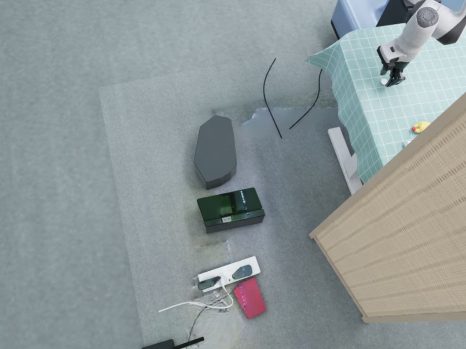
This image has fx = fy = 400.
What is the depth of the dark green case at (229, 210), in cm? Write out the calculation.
Physical span ≈ 30.5 cm
Endpoints: (201, 216), (261, 204)
Apparent span = √((261 − 201)² + (216 − 204)²) = 61 px
Depth = focal length × physical span / apparent span = 400 × 30.5 / 61 = 200.0 cm
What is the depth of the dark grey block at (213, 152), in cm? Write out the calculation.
Physical span ≈ 37.5 cm
Endpoints: (210, 118), (217, 186)
Apparent span = √((217 − 210)² + (186 − 118)²) = 68 px
Depth = focal length × physical span / apparent span = 400 × 37.5 / 68 = 220.6 cm
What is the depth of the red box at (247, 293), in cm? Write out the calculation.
Physical span ≈ 17.0 cm
Endpoints: (242, 282), (257, 314)
Apparent span = √((257 − 242)² + (314 − 282)²) = 35 px
Depth = focal length × physical span / apparent span = 400 × 17.0 / 35 = 194.3 cm
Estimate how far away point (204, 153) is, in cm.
208.6
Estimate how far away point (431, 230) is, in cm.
112.6
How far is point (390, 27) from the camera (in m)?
1.676
